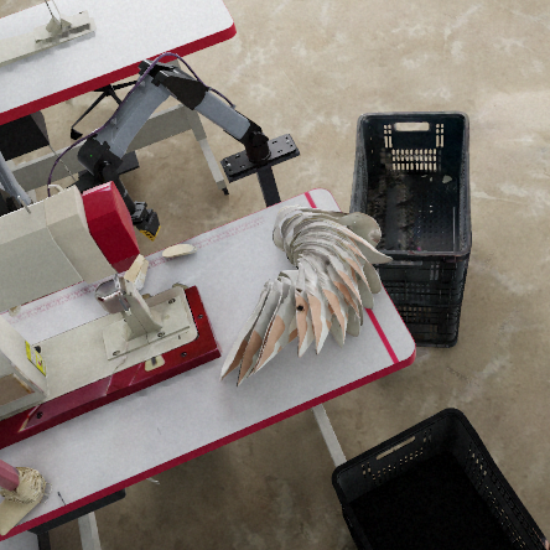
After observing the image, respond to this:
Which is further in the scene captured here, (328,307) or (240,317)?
(240,317)

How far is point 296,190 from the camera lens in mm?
2738

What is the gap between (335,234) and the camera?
1.428 meters

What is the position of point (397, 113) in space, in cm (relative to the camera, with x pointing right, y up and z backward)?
(39.3, 52.1, -204.9)

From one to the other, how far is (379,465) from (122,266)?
796 millimetres

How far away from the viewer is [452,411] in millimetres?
1500

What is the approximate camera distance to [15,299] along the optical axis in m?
1.245

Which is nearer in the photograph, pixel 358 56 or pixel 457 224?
pixel 457 224

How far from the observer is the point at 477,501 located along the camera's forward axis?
65.23 inches

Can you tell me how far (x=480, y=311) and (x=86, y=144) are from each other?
149.8 cm

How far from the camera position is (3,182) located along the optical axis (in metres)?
1.568

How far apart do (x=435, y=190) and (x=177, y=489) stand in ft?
4.381

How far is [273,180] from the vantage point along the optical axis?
1827mm

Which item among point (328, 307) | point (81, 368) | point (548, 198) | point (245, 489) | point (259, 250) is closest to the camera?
point (328, 307)

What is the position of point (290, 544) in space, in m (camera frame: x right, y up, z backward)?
(0.048, -0.824, -1.973)

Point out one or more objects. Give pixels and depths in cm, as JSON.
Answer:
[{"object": "black plastic crate", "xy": [440, 320], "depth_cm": 208.6}]

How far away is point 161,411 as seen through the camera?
142.3 centimetres

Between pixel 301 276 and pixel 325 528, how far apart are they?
991mm
